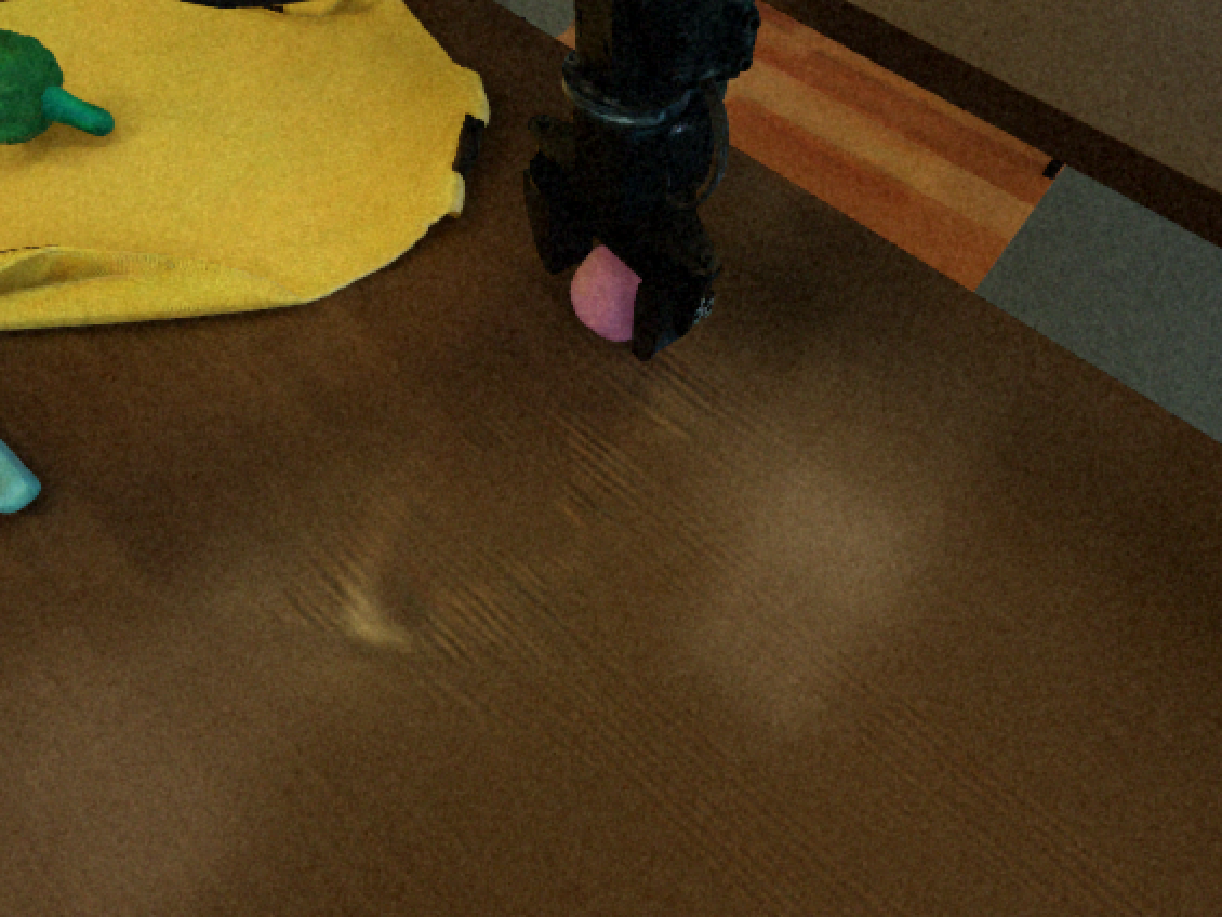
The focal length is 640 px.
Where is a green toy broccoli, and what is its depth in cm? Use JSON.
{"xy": [14, 94], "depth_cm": 29.2}
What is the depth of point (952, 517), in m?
0.27
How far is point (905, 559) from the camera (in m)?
0.26
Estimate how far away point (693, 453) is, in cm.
27.4
